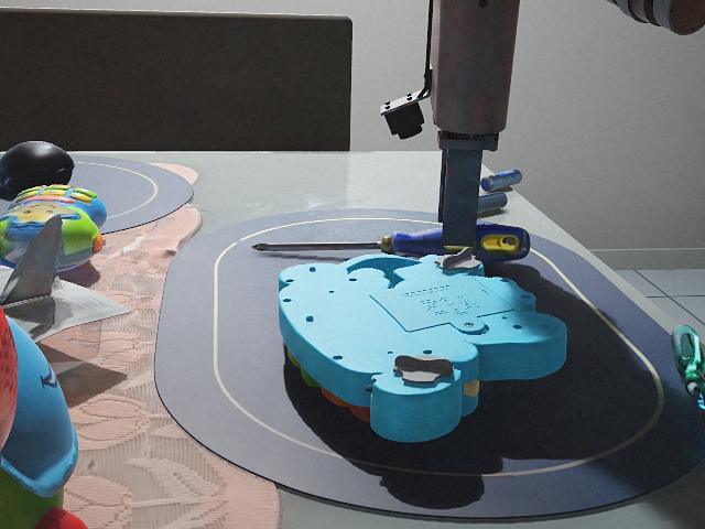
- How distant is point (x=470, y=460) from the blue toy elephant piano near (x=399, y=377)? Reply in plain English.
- Approximately 4.9 centimeters.
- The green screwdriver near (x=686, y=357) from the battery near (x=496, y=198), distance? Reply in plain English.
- About 33.7 centimeters, straight-line.
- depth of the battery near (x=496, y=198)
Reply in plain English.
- Estimated at 82.3 centimeters.
